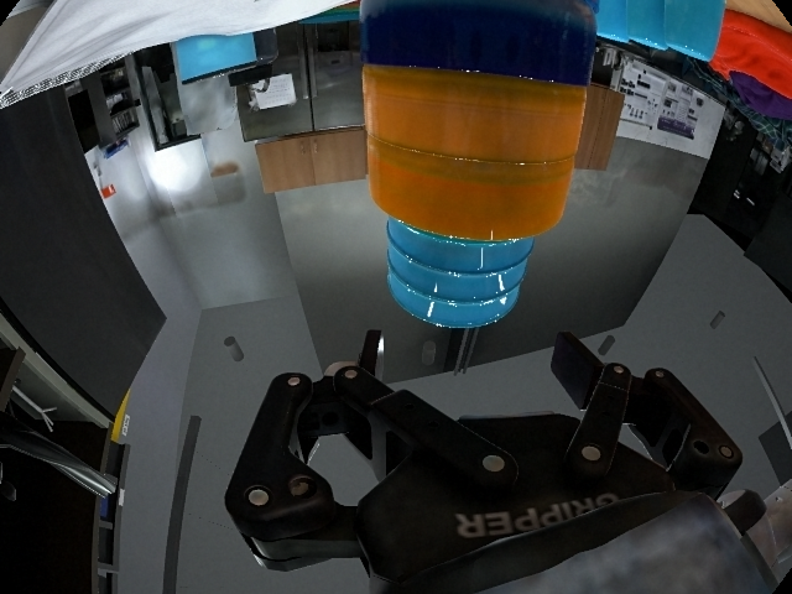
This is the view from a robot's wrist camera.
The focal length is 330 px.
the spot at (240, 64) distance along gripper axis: 16 cm.
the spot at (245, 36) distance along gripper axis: 16 cm.
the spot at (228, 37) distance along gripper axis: 14 cm.
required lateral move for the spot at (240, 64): Left.
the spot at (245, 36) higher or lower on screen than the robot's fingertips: Higher.
